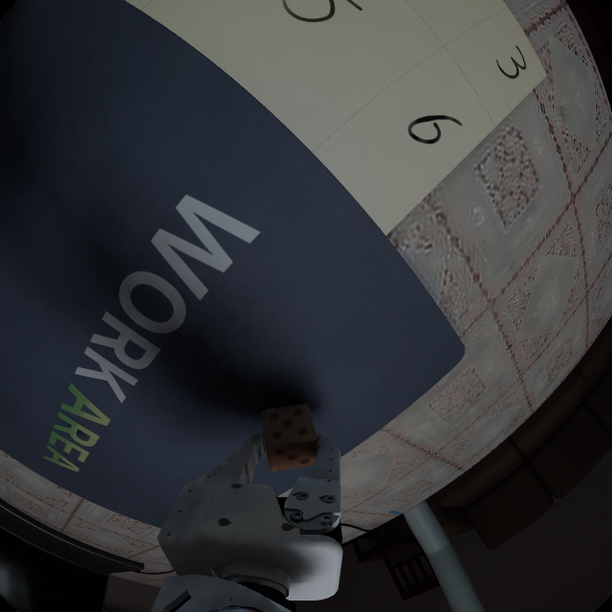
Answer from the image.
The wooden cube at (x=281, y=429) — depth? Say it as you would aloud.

Six inches.

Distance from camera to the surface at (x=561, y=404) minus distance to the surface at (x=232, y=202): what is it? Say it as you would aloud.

Forty-two inches.

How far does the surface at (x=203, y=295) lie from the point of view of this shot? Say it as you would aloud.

Five inches.

